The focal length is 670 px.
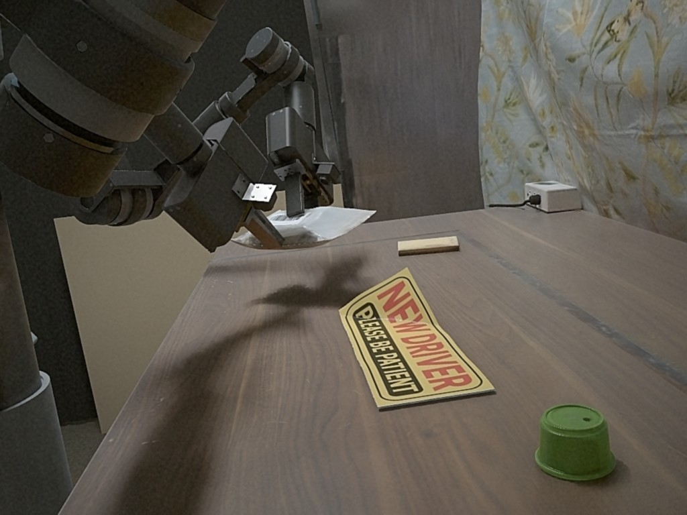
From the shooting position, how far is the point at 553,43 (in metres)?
1.15

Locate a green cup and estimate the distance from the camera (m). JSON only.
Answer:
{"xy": [566, 454], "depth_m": 0.419}

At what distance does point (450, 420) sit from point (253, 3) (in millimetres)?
2235

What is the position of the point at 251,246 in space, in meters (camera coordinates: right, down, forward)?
(-0.124, -0.015, 0.902)

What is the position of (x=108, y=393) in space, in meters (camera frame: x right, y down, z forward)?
(-0.904, 0.522, 2.572)

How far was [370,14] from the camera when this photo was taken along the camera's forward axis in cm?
238.1

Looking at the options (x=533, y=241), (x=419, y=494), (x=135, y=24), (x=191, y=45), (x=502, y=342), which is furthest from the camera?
(x=533, y=241)

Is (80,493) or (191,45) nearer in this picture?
(191,45)

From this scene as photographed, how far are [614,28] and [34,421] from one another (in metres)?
0.96

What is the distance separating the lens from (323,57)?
2.40 m

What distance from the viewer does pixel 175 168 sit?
1.12 metres

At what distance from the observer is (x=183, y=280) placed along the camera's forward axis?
8.217 feet

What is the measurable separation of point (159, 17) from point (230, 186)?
0.45 meters

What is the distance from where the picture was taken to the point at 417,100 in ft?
8.13

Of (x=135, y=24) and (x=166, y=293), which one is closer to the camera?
(x=135, y=24)

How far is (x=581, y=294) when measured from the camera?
79.2 cm

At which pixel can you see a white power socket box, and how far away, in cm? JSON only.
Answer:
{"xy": [549, 202], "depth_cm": 132.4}

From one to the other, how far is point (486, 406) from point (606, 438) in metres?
0.12

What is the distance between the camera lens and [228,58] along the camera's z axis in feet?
8.12
